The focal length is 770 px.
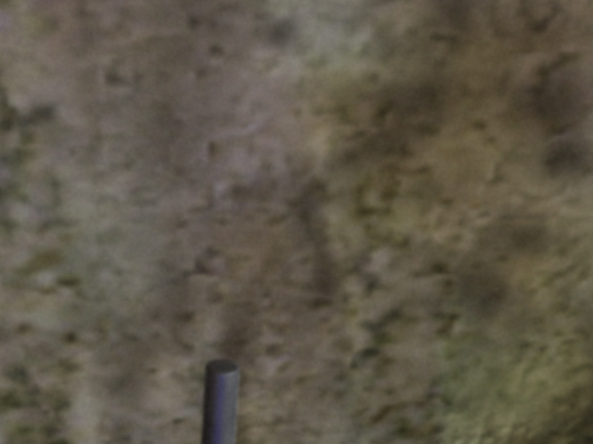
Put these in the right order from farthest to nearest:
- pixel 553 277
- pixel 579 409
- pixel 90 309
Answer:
pixel 579 409
pixel 553 277
pixel 90 309

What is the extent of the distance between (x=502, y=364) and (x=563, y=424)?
3.8cm

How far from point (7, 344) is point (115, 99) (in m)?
0.080

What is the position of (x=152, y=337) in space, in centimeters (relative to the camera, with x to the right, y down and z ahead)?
(-4.0, 3.2, 21.4)

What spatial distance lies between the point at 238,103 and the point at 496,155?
0.067 meters

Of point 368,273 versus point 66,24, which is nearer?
point 66,24

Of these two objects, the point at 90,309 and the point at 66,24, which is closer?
the point at 66,24

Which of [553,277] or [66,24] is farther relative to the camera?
[553,277]

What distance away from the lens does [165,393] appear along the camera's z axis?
0.743 ft

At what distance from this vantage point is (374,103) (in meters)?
0.185

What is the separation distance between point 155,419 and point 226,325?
0.041m

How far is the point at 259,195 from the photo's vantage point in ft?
0.635

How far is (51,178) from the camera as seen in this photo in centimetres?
17.9

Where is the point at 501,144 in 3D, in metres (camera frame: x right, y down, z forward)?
(0.050, -0.020, 0.199)

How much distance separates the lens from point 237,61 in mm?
171

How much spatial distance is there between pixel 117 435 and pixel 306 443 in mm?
59

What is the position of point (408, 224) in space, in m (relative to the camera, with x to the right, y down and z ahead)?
(0.028, 0.000, 0.208)

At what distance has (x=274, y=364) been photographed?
0.228 metres

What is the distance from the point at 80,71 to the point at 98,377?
0.310 feet

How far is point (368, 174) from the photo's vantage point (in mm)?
196

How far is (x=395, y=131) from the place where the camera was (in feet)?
0.625

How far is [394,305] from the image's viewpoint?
8.78 inches

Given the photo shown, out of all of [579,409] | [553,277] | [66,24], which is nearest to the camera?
[66,24]
